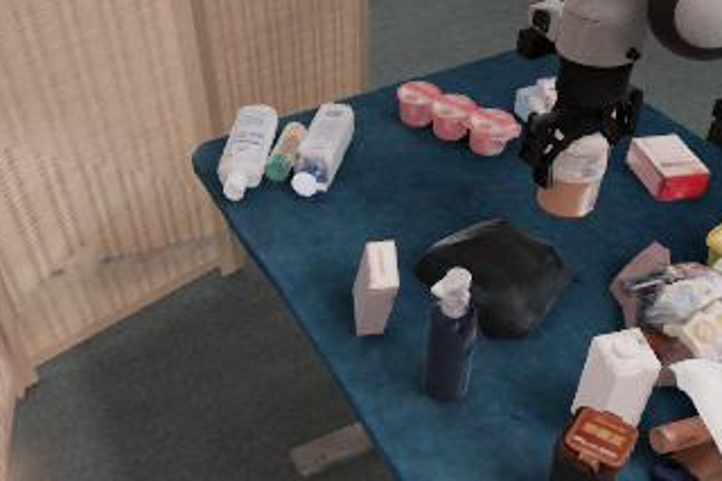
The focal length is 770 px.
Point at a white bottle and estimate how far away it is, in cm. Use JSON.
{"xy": [335, 134], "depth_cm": 117.7}
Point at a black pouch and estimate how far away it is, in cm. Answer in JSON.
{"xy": [529, 265], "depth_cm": 94.4}
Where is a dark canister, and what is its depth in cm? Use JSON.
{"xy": [594, 452], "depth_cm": 67.7}
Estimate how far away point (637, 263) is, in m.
0.965
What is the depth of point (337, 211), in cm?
113.9
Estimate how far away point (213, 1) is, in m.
1.662
